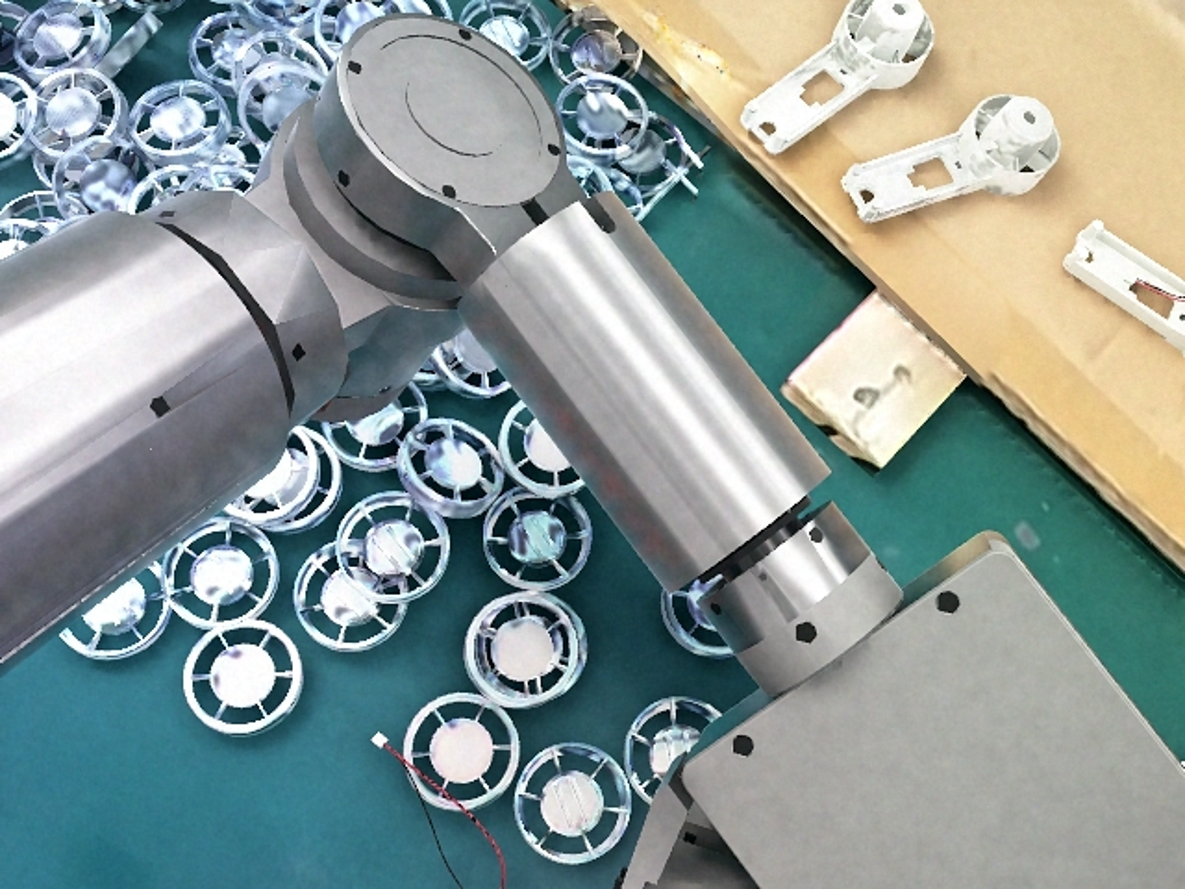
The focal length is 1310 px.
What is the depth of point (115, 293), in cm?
26.7
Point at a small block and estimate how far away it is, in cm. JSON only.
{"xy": [876, 376], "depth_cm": 51.0}
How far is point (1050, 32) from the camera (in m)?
0.571
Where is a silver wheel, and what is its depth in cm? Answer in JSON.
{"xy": [678, 739], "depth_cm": 45.8}
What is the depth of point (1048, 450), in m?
0.503
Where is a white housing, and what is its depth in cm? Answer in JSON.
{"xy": [1108, 269], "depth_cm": 52.4}
